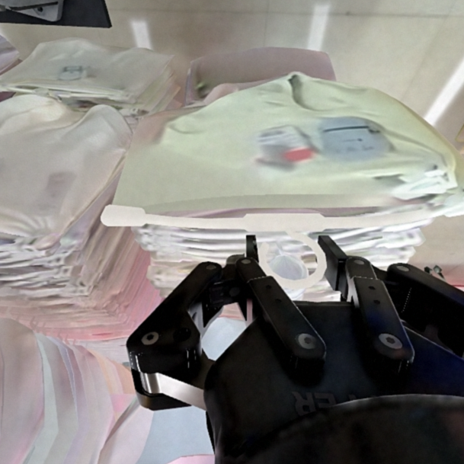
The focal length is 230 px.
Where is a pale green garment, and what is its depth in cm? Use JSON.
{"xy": [241, 158], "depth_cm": 21.9}
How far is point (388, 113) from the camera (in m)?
0.23
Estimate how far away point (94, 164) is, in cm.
31.1
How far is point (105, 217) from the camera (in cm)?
18.4
